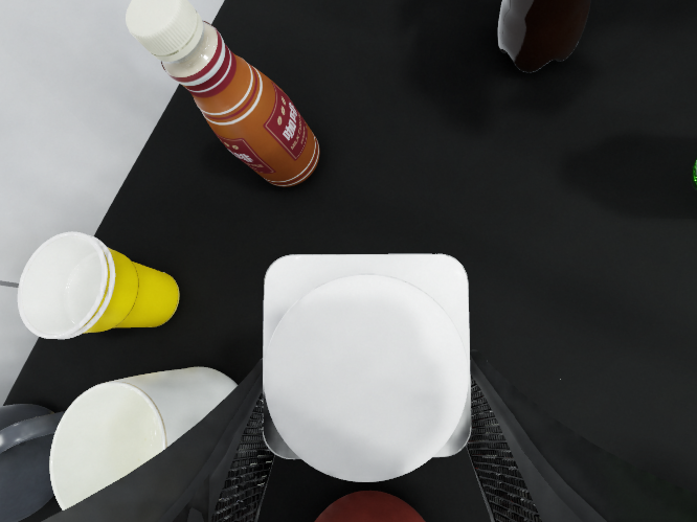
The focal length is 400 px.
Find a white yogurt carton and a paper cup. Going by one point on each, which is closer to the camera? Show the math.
White yogurt carton: at (343, 355), depth ≈ 7.7 cm
Paper cup: at (80, 273), depth ≈ 31.3 cm
Depths: 7.7 < 31.3
Answer: white yogurt carton
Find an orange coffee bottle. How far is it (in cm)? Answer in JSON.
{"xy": [192, 63], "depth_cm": 21.5}
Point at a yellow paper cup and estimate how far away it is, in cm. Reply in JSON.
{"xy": [135, 296], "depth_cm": 29.7}
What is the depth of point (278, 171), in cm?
31.0
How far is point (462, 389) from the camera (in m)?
0.08
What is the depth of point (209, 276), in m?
0.35
